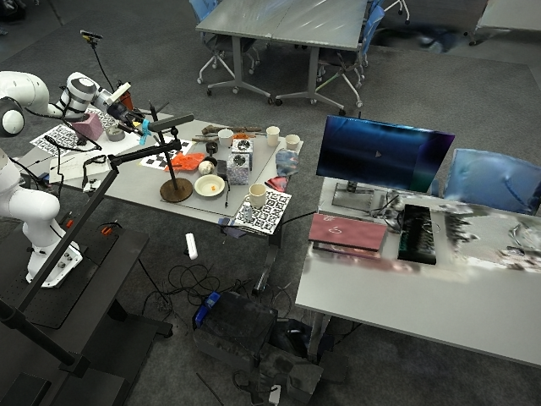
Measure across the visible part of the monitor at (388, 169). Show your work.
True span ≈ 52.2 cm
Edges: (318, 158), (434, 177)
Span in the image = √((434 − 318)² + (177 − 158)²) = 118 px
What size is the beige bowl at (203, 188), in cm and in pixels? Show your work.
True span ≈ 15.7 cm
Edges: (194, 185), (224, 185)
Span in the image = 224 − 194 = 30 px
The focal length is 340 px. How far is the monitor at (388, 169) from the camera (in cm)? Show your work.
Distance = focal length × true span ÷ span in the image = 340 × 52.2 ÷ 118 = 150.4 cm
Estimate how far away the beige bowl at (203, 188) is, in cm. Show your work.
Distance = focal length × true span ÷ span in the image = 340 × 15.7 ÷ 30 = 177.9 cm
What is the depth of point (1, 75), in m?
1.030
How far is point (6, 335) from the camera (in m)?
1.262
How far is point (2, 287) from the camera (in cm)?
139.0
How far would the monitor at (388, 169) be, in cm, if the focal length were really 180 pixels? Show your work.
Distance = focal length × true span ÷ span in the image = 180 × 52.2 ÷ 118 = 79.6 cm
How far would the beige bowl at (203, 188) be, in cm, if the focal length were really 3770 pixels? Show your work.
Distance = focal length × true span ÷ span in the image = 3770 × 15.7 ÷ 30 = 1973.0 cm
